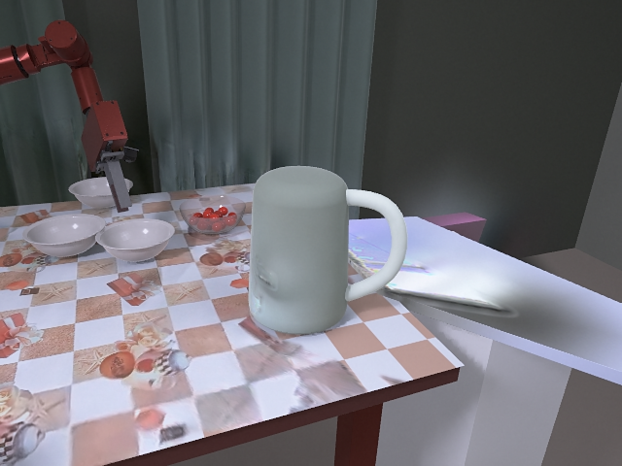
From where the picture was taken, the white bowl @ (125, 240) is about 3.0 feet away.
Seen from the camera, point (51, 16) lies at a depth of 4.1 feet.
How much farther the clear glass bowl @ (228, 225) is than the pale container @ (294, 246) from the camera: 1.1 feet.
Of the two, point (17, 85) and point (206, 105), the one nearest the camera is point (17, 85).
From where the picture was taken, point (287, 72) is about 5.1 feet away.
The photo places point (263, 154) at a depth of 5.2 feet.
